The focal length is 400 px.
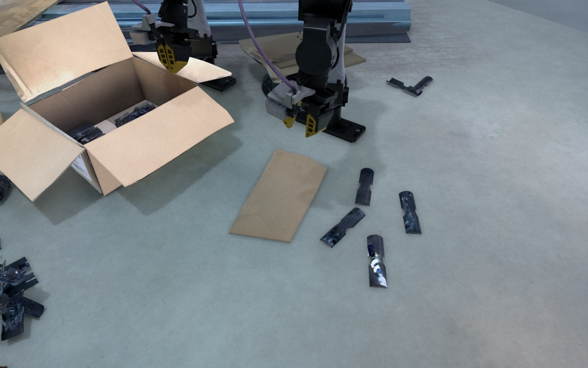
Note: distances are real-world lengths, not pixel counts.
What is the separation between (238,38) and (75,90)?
0.68m

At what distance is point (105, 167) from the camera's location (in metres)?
0.80

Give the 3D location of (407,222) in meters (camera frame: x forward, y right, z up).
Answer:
(0.838, 0.241, -0.081)

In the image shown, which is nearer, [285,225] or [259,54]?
[285,225]

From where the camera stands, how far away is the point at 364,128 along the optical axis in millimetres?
1071

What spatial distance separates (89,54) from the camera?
1043 millimetres

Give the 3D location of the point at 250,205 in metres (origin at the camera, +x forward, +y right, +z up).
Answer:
(0.879, -0.097, -0.047)

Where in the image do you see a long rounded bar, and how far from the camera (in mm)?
(404, 24), 1492 mm

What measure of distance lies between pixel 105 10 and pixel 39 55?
0.22 m

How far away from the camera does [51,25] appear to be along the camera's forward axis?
1.00 m

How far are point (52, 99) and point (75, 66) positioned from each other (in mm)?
105

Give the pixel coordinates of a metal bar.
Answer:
[359,29]

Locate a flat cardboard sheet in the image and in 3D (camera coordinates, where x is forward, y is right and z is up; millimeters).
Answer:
[282,200], at (889, -25, -38)

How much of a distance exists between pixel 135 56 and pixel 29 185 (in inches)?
30.27

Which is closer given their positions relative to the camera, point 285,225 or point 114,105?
point 285,225

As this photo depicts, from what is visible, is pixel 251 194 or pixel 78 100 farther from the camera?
pixel 78 100

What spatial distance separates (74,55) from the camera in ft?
3.35

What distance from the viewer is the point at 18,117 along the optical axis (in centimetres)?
92.7

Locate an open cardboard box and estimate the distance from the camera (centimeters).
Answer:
(40, 160), 83.6 centimeters

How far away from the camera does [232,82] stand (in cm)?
124.7

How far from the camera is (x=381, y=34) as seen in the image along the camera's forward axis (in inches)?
60.67
